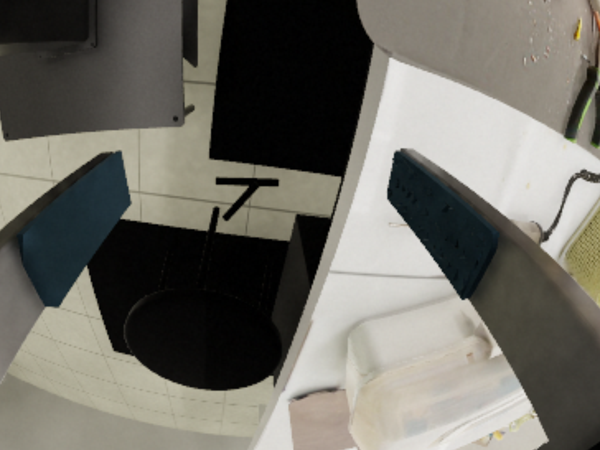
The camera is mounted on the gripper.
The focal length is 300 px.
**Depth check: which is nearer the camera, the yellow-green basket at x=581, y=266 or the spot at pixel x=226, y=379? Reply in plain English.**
Between the yellow-green basket at x=581, y=266 and the spot at pixel x=226, y=379, the one that comes first in depth is the yellow-green basket at x=581, y=266.

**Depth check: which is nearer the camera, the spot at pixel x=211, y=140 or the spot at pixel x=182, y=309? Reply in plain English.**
Between the spot at pixel x=211, y=140 and the spot at pixel x=182, y=309, the one that comes first in depth is the spot at pixel x=182, y=309.

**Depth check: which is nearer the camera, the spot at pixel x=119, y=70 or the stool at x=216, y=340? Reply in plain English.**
Between the spot at pixel x=119, y=70 and the stool at x=216, y=340, the one that comes first in depth is the spot at pixel x=119, y=70.

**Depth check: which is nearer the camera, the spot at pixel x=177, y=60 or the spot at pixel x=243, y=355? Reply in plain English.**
Between the spot at pixel x=177, y=60 and the spot at pixel x=243, y=355, the one that comes first in depth is the spot at pixel x=177, y=60.

